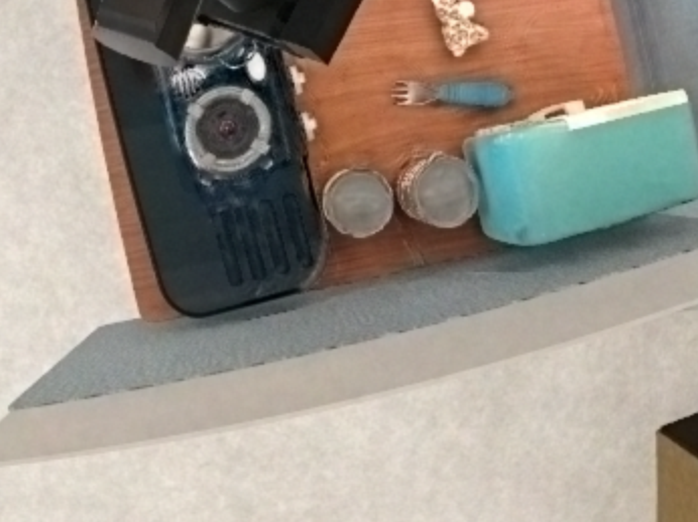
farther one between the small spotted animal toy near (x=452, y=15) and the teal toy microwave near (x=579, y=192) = the small spotted animal toy
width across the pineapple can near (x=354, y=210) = 6.9 centimeters
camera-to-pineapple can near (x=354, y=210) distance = 63.7 centimeters
